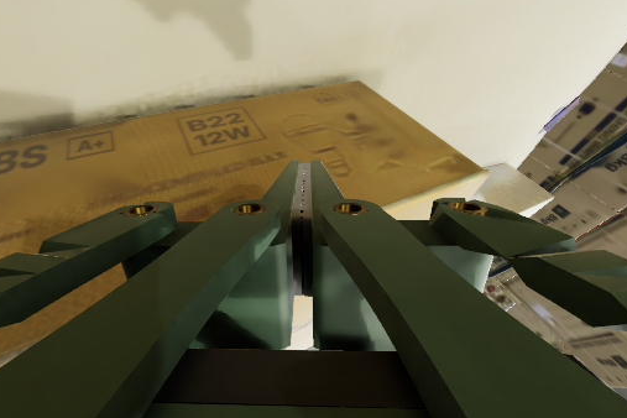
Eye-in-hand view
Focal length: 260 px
For the fingers to point straight at the spot at pixel (186, 196), how much horizontal and vertical travel is needed in mm?

left by 71, down by 14

How far is the spot at pixel (329, 24) laterally from where the fingertips are in mm?

right by 18

Is the spot at pixel (186, 196) beyond where the jaws end up after a 40mm advance along their pointing direction? Return a boolean.

false

find the forward offset of the spot at pixel (329, 24) from the fingertips along the gripper's pointing direction
I need it in mm. Number only.

164

